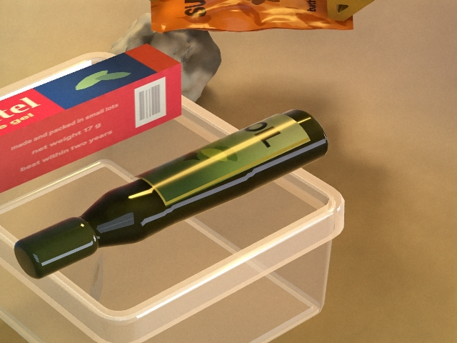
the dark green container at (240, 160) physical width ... 0.8 inches
